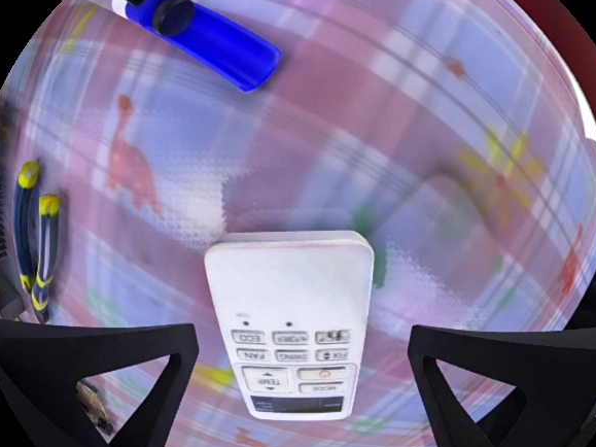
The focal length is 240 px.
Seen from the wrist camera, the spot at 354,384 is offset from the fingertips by 25 millimetres to the right.
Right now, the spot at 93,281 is 140 millimetres from the gripper tips.
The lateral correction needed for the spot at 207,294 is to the left.
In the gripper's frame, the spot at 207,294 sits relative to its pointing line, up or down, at 11 millimetres up.
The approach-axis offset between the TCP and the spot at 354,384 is 9 millimetres.
